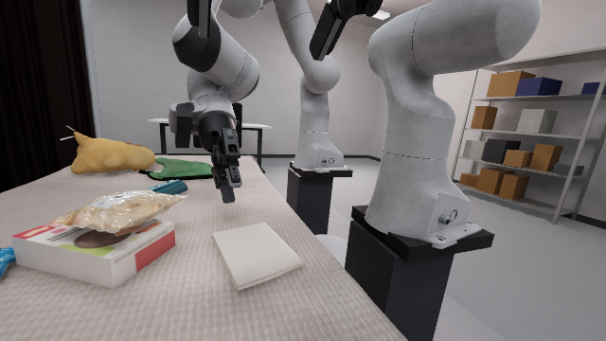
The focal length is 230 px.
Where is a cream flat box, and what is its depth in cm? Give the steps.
Position in the image: (245, 253)
Endpoints: (224, 263), (282, 240)
Span in pixels = √((282 - 224)² + (263 - 240)²) = 62 px
Real span ≈ 9.9 cm
Distance = focal length · real span / span in pixels = 230 · 9.9 / 62 = 36.7 cm
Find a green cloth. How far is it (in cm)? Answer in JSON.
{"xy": [192, 173], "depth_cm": 70.4}
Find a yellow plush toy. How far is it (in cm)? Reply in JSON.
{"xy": [102, 149], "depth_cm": 67.6}
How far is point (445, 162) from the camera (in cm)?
39.3
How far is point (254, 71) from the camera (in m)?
0.50
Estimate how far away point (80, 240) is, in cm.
28.8
